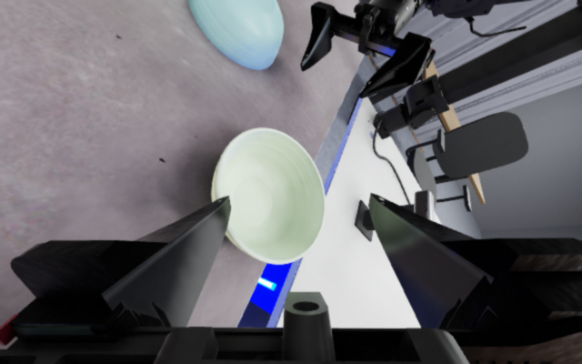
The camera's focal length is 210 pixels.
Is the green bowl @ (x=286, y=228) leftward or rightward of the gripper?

left

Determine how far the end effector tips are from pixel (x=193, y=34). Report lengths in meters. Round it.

0.25

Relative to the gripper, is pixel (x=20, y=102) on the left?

Yes

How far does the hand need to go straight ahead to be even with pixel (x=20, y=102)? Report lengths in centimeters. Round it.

3

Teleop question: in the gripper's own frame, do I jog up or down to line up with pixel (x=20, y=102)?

up

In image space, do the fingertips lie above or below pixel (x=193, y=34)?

Below

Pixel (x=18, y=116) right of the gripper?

No

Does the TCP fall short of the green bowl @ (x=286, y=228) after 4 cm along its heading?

Yes

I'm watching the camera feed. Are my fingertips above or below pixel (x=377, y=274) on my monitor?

Above

